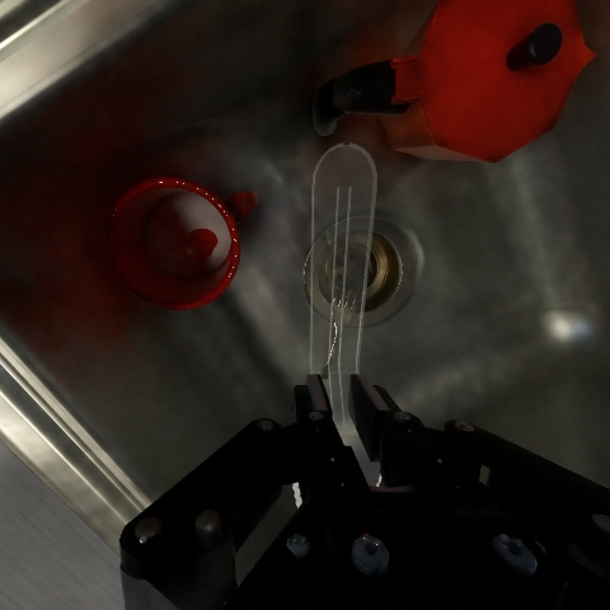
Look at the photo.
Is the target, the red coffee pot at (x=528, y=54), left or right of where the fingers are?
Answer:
right
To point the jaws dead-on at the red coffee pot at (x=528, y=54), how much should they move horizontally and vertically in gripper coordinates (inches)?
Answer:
right 4.0 and up 6.6
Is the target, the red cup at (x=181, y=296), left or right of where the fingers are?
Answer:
left
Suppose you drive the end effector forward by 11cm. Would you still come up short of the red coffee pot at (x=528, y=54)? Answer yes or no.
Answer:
No.
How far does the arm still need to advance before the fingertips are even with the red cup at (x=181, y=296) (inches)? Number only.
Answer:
4.0
